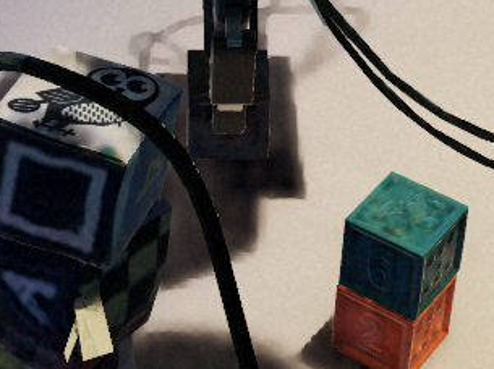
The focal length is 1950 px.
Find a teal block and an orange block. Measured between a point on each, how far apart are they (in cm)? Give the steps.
Teal block: at (415, 262), depth ≈ 113.3 cm
Orange block: at (396, 353), depth ≈ 118.3 cm
Gap in the image plane ≈ 6.0 cm
Depth gap = 118.3 − 113.3 = 5.0 cm
Straight-line distance = √(gap in the image plane² + depth gap²) = √(6.0² + 5.0²) = 7.8 cm
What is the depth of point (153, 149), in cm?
104.0
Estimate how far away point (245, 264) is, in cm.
127.2
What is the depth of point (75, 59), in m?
1.063
